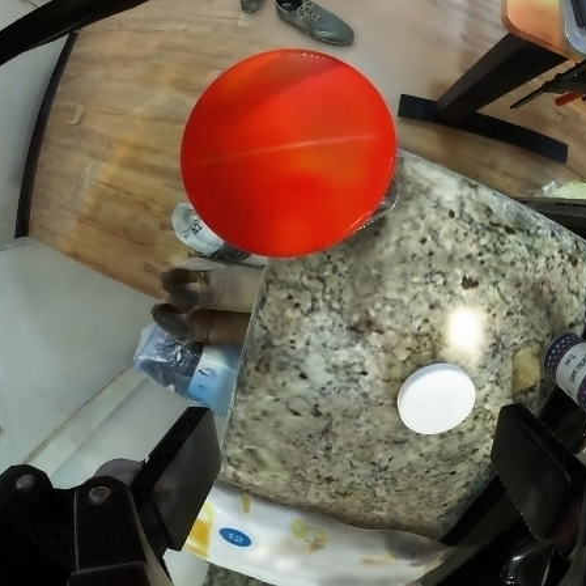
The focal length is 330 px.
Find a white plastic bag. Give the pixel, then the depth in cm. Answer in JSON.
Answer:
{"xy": [374, 557], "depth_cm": 25.4}

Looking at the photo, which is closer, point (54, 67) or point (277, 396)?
point (277, 396)

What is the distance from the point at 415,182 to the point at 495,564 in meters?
0.437

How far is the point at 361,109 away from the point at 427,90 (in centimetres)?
109.7

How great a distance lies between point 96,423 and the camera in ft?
1.959

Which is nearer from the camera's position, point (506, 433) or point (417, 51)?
point (506, 433)

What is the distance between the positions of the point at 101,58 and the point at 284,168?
1.596 m

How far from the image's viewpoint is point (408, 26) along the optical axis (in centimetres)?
80.5

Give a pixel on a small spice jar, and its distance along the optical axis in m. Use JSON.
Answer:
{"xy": [580, 366], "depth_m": 0.168}

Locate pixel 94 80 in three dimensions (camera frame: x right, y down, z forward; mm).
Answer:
(-907, -881, 1030)

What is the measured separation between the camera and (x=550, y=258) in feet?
0.646

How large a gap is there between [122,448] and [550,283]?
754mm

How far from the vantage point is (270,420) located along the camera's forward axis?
274 mm

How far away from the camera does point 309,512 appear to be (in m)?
0.295

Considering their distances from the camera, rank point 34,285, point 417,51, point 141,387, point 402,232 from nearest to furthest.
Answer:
1. point 402,232
2. point 141,387
3. point 417,51
4. point 34,285

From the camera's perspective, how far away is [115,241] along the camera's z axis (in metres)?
1.201

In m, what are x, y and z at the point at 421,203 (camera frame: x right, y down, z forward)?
(0.088, -0.061, 0.205)

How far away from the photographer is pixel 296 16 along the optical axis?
2.574 ft

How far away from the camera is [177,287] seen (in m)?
0.588
